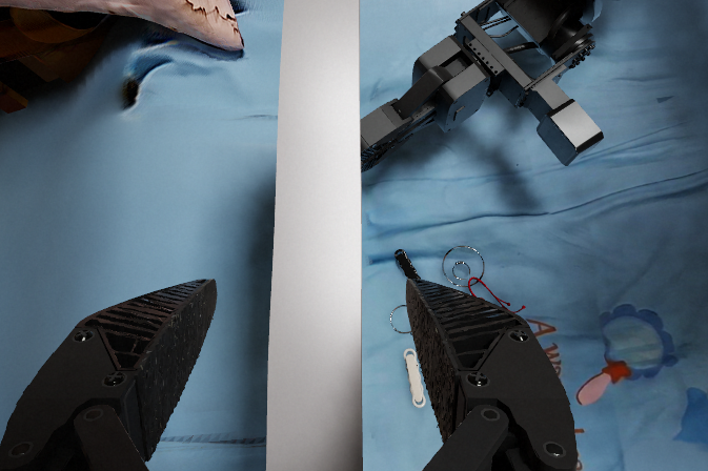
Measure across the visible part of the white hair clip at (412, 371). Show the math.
Actual size ≈ 5.8 cm
Endpoints: (408, 348), (420, 407)
Size in pixels = sqrt((420 - 408)^2 + (407 - 348)^2) = 60 px
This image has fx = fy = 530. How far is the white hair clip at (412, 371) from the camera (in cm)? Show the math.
Distance = focal length * actual size / size in pixels = 530 * 5.8 / 60 = 51.2 cm
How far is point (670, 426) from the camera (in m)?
0.470
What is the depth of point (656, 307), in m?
0.510
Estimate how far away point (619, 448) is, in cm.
47.3
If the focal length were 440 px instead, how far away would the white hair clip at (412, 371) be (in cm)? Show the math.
Distance = focal length * actual size / size in pixels = 440 * 5.8 / 60 = 42.5 cm
